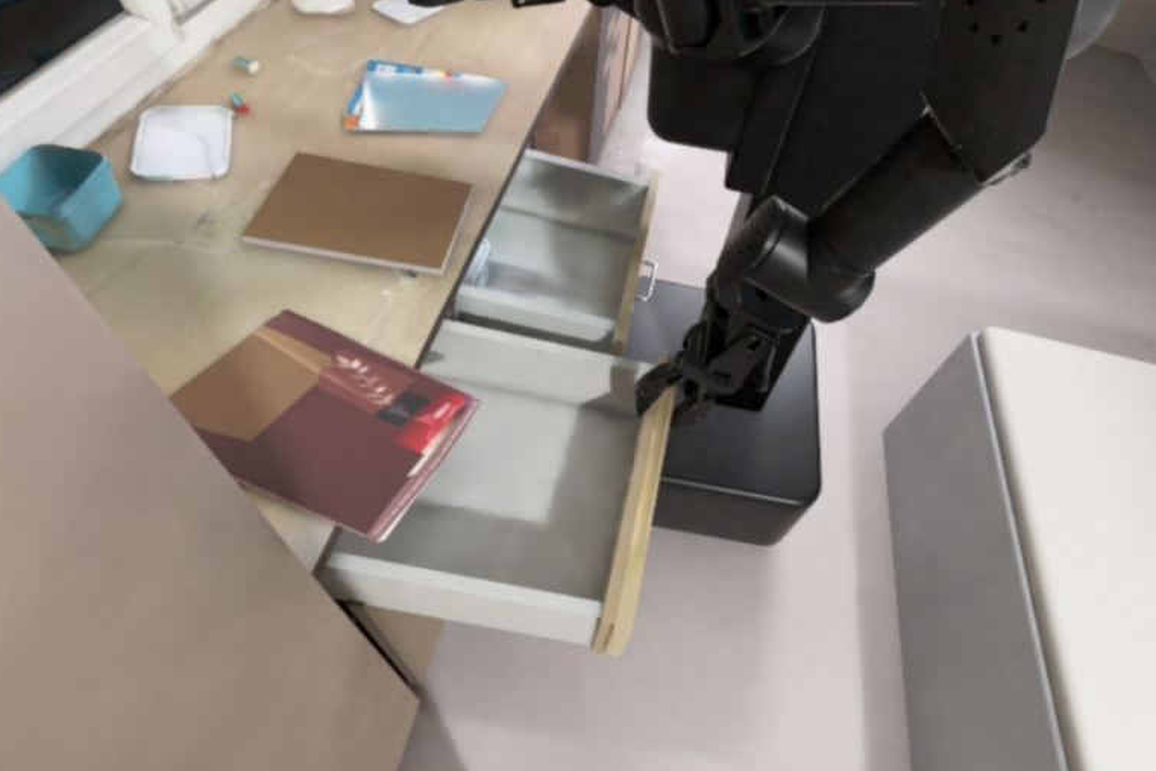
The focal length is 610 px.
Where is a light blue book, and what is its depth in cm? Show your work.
Location: (419, 90)
Endpoints: (352, 94), (499, 97)
Span in the image = √((499 - 352)² + (97 - 94)²) = 147 px
Actual span ≈ 25.2 cm
Distance = focal length · actual span / span in the image = 610 · 25.2 / 147 = 104.6 cm
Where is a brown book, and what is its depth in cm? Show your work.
Location: (337, 217)
Endpoints: (267, 196), (458, 231)
Span in the image = √((458 - 267)² + (231 - 196)²) = 194 px
Actual span ≈ 27.7 cm
Distance = focal length · actual span / span in the image = 610 · 27.7 / 194 = 87.1 cm
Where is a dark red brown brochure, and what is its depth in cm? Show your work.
Location: (367, 405)
Endpoints: (206, 368), (432, 474)
Span in the image = √((432 - 206)² + (474 - 368)²) = 250 px
Actual span ≈ 30.9 cm
Distance = focal length · actual span / span in the image = 610 · 30.9 / 250 = 75.4 cm
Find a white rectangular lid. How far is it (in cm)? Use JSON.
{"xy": [160, 147], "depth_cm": 93.2}
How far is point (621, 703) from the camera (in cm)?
128.2
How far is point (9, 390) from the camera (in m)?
0.273
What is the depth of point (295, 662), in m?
0.618
